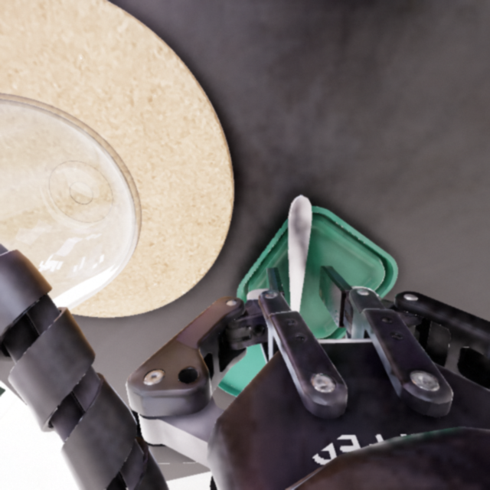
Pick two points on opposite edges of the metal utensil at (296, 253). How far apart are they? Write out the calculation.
Real span ≈ 1.1 cm
Edge pixels: (288, 253), (307, 253)
Span in pixels = 307 - 288 = 19 px
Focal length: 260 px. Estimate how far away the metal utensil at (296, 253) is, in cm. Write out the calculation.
Depth = focal length · real span / span in pixels = 260 · 1.1 / 19 = 15.1 cm
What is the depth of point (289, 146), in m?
0.148
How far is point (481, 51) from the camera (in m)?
0.131
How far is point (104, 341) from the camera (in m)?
0.205
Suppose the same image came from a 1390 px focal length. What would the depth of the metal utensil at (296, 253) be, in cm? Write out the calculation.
Depth = focal length · real span / span in pixels = 1390 · 1.1 / 19 = 80.5 cm
